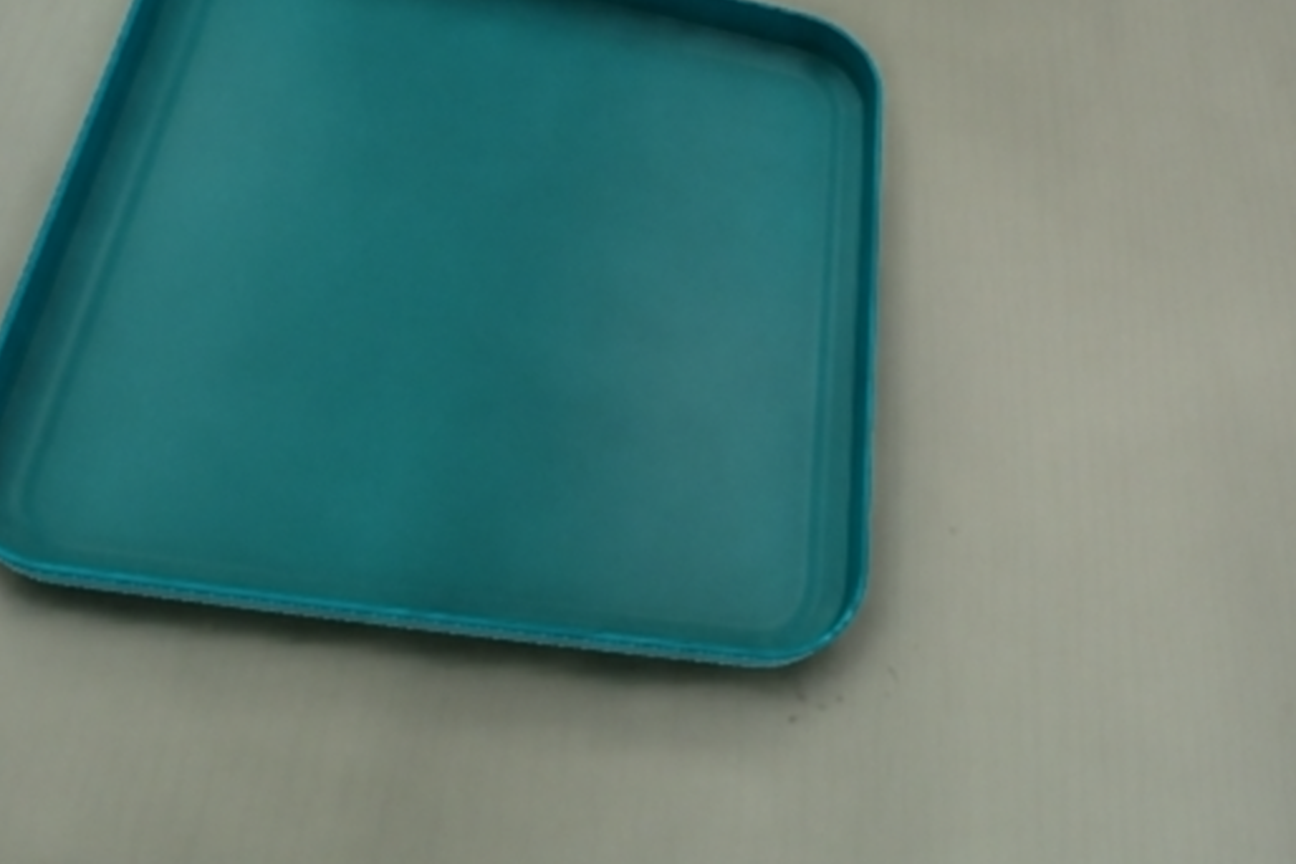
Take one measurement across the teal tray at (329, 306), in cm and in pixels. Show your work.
Physical span ≈ 19.0 cm
Edge pixels: (43, 220), (876, 324)
Span in pixels = sqrt((876 - 43)^2 + (324 - 220)^2) = 839 px
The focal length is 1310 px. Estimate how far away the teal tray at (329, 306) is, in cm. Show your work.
Depth = focal length * physical span / span in pixels = 1310 * 19.0 / 839 = 29.7 cm
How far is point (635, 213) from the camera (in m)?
0.335
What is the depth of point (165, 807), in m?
0.245
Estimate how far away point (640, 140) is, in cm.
34.6
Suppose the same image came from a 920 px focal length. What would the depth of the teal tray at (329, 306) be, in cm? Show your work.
Depth = focal length * physical span / span in pixels = 920 * 19.0 / 839 = 20.8 cm
